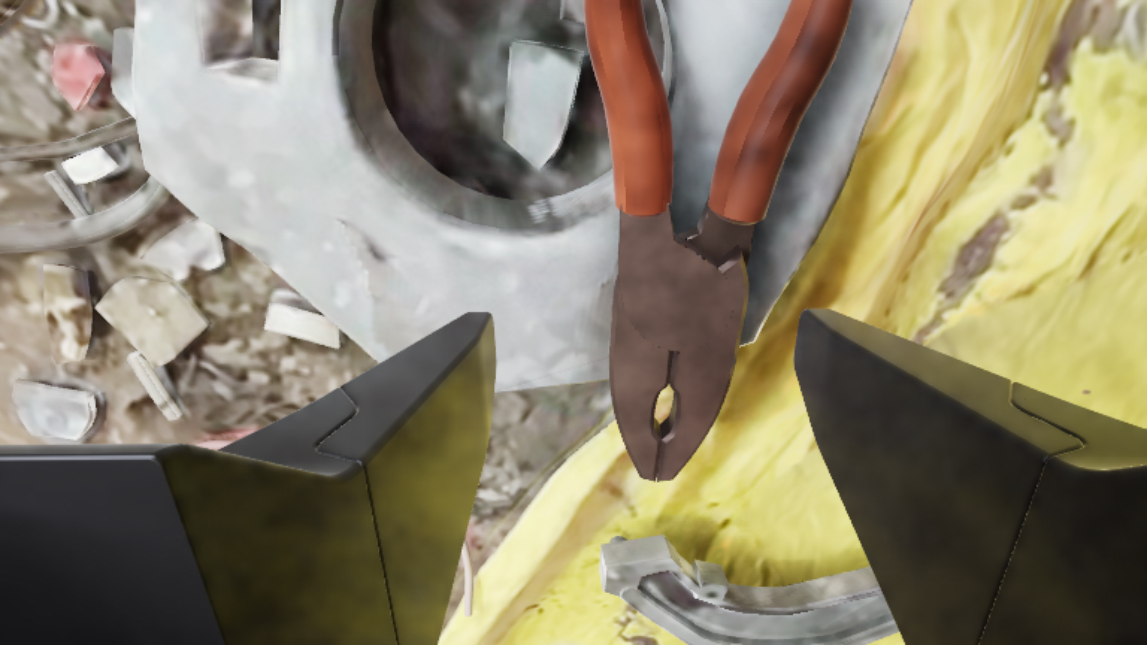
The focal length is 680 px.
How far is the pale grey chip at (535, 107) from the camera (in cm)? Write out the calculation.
Physical span ≈ 3.0 cm
Edge pixels: (525, 158), (548, 44)
Span in the image = √((548 − 525)² + (158 − 44)²) = 116 px
Distance = focal length × physical span / span in the image = 680 × 3.0 / 116 = 17.6 cm
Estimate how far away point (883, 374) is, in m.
0.081
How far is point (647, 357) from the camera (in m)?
0.162
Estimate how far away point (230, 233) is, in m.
0.169
